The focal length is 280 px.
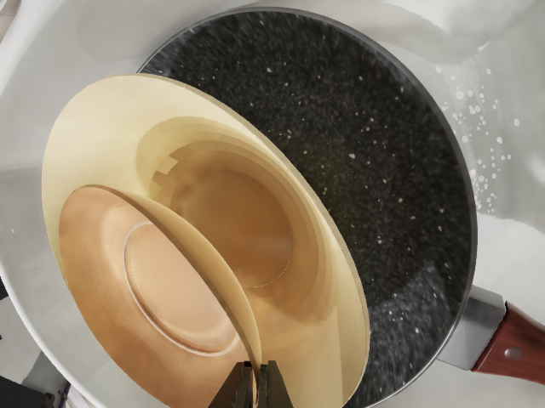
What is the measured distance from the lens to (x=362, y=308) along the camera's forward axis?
0.06 m

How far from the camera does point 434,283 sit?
0.10 meters

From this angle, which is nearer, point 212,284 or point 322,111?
point 212,284

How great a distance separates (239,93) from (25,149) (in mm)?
193

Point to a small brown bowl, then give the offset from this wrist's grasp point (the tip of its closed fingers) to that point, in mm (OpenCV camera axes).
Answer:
(163, 344), offset (-60, 24, 56)

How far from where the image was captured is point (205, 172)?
157 mm

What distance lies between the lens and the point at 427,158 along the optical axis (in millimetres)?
99

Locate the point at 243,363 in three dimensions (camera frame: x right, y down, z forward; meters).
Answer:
(-0.010, 0.054, 0.083)

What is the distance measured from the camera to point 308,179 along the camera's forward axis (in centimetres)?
15.2

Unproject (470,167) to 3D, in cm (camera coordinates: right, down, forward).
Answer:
(13.4, -2.5, 15.2)

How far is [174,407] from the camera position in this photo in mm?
116

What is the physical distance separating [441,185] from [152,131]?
5.16 inches

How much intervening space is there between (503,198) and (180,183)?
21.6cm

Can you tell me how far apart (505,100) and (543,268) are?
0.11 m

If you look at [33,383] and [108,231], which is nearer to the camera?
[108,231]

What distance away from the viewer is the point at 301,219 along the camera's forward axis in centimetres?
13.5

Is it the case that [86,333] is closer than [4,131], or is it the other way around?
[4,131]

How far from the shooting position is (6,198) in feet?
0.55
